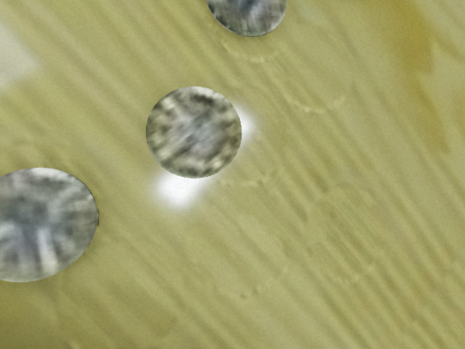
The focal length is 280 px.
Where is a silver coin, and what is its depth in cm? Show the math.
Pixel: (0, 230)
Edges: (5, 175), (54, 274)
Size in the image = √((54 - 5)² + (274 - 175)²) = 110 px
Physical size ≈ 2.5 cm
Depth = focal length · physical size / size in the image = 280 · 2.5 / 110 = 6.4 cm
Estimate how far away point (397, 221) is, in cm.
9.5
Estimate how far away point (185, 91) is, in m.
0.08
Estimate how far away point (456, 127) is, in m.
0.11
